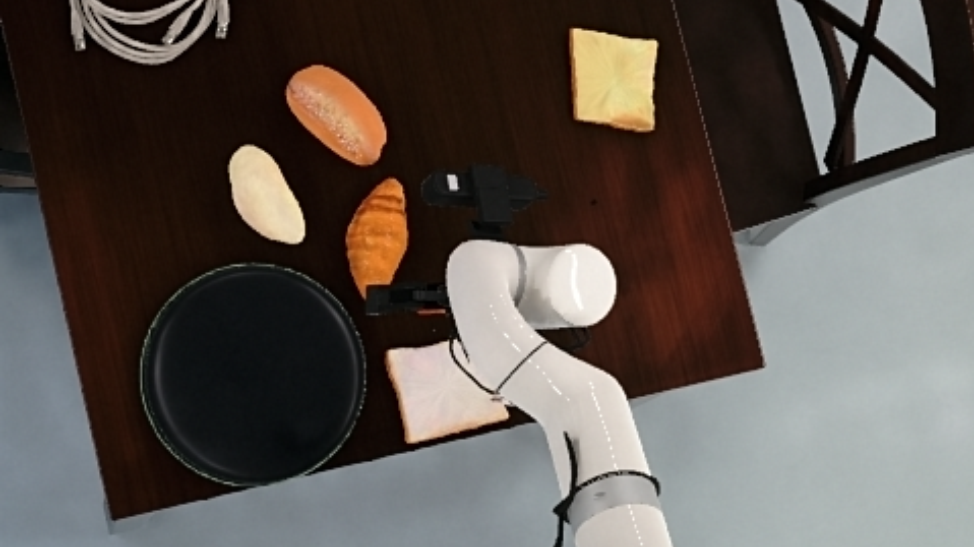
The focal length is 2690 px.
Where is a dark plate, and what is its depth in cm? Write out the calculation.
Location: (242, 381)
Edges: (144, 375), (365, 375)
Span in pixels = 365 - 144 = 221 px
True span ≈ 25.4 cm
Depth = focal length × true span / span in pixels = 2690 × 25.4 / 221 = 309.2 cm
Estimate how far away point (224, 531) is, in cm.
385.6
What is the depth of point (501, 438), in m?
3.97
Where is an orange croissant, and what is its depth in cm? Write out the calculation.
Location: (377, 216)
Edges: (345, 238), (406, 238)
Span in pixels = 406 - 345 = 61 px
True span ≈ 7.1 cm
Depth = focal length × true span / span in pixels = 2690 × 7.1 / 61 = 313.1 cm
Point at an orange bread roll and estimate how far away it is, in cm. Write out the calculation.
Location: (348, 108)
Edges: (296, 73), (379, 156)
Span in pixels = √((379 - 296)² + (156 - 73)²) = 117 px
True span ≈ 14.1 cm
Depth = focal length × true span / span in pixels = 2690 × 14.1 / 117 = 324.2 cm
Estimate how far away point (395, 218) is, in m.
3.17
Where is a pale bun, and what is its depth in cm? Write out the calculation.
Location: (247, 167)
Edges: (238, 150), (286, 241)
Span in pixels = √((286 - 238)² + (241 - 150)²) = 103 px
True span ≈ 12.1 cm
Depth = focal length × true span / span in pixels = 2690 × 12.1 / 103 = 316.0 cm
